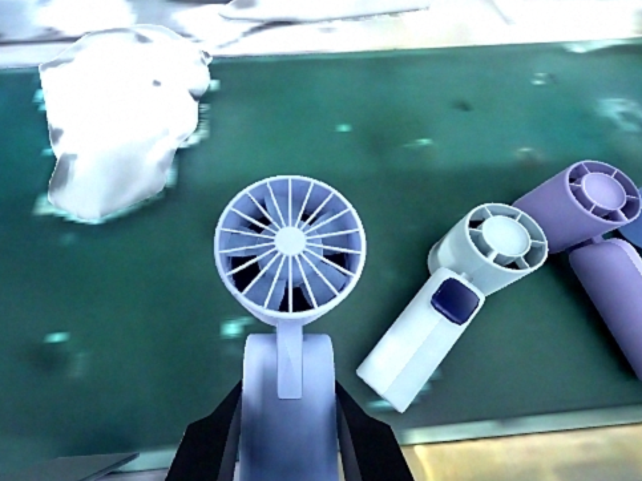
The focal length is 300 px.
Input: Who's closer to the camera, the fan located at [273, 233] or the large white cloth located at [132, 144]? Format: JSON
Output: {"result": "fan"}
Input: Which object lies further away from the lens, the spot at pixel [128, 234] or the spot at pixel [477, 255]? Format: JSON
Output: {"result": "spot at pixel [128, 234]"}
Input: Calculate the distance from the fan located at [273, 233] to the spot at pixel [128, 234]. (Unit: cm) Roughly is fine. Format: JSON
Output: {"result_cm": 20}
